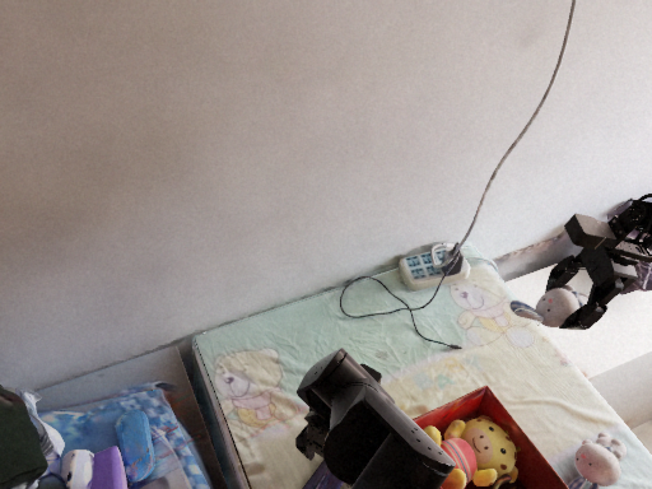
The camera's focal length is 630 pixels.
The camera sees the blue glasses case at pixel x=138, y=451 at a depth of 1.2 metres.
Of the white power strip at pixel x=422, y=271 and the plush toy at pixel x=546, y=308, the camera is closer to the plush toy.
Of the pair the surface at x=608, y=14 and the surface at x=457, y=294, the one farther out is the surface at x=457, y=294.
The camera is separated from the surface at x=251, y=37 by 1.0 metres.
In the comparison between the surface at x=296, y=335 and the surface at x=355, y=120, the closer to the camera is the surface at x=355, y=120.
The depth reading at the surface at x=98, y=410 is 1.3 metres.
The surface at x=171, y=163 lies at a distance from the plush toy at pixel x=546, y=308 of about 0.7 metres.
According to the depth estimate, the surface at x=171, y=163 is 1.1 metres from the camera.
